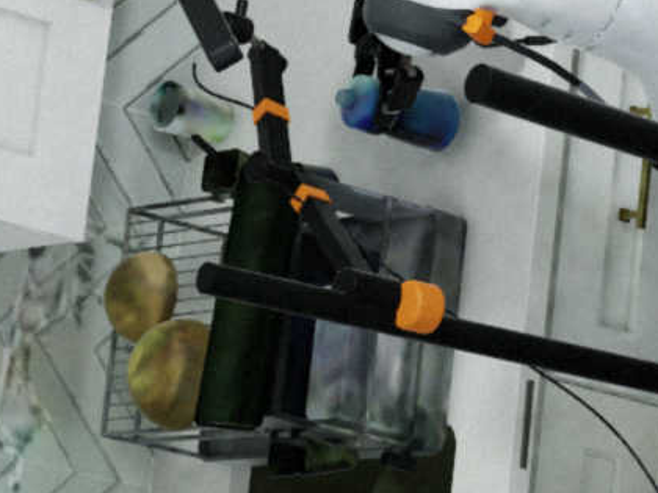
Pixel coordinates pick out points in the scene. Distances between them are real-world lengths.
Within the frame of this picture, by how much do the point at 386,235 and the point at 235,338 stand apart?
203 millimetres

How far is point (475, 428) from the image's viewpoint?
438.6cm

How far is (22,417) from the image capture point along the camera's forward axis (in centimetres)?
471.3

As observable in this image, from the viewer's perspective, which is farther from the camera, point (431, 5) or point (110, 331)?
point (110, 331)

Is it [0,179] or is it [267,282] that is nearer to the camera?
[267,282]

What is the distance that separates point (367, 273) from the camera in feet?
12.945

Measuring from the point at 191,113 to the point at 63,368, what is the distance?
0.344 m

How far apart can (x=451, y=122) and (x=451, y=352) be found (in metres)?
0.260

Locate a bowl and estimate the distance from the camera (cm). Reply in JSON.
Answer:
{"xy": [148, 295], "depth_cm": 451.4}

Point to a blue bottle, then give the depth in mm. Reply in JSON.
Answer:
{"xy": [356, 102], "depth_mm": 4427}

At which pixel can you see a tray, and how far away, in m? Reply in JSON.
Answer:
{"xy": [237, 409], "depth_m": 4.336}

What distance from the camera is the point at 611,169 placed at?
450.1cm

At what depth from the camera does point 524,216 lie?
173.11 inches

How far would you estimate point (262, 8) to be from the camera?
15.922 feet

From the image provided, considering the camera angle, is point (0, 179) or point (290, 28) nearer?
point (0, 179)

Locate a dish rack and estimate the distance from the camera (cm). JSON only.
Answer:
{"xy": [431, 359], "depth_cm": 441.4}

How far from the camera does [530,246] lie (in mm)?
4378

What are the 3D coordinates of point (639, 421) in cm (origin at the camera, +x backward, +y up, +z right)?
(-449.7, -19.7, 34.9)

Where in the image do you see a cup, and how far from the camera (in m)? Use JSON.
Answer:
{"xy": [196, 110], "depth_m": 4.812}

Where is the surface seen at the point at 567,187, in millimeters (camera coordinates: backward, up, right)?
(-4456, 66, 266)

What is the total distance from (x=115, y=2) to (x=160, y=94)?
125mm

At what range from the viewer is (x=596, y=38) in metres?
3.784
